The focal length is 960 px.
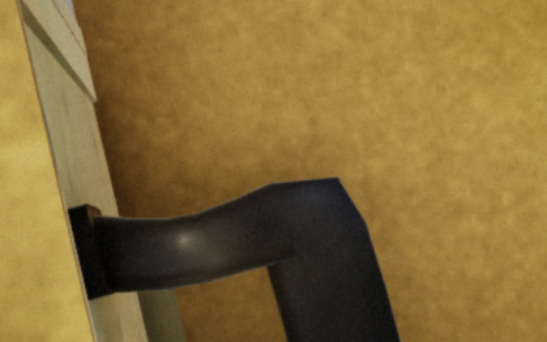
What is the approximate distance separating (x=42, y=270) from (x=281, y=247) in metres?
0.090

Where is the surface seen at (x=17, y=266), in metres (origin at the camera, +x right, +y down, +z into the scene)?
(-0.052, 0.019, 0.192)

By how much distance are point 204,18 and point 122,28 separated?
0.037 m

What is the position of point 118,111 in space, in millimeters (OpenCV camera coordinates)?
(-69, -27, 429)

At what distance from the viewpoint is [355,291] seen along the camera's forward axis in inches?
10.78

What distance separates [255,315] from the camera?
0.427 m

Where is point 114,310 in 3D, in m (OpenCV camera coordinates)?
(-0.051, 0.045, 0.308)

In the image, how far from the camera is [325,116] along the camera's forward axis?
43.5 centimetres

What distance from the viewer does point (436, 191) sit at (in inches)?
17.19

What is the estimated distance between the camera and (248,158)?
1.416ft

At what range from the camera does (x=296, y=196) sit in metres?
0.271

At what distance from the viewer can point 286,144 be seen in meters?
0.433

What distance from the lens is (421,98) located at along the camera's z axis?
439 mm

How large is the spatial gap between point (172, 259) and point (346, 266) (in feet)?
0.165

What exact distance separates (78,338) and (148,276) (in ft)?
0.220

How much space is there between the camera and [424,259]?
1.424ft

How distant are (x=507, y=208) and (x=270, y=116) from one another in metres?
0.114
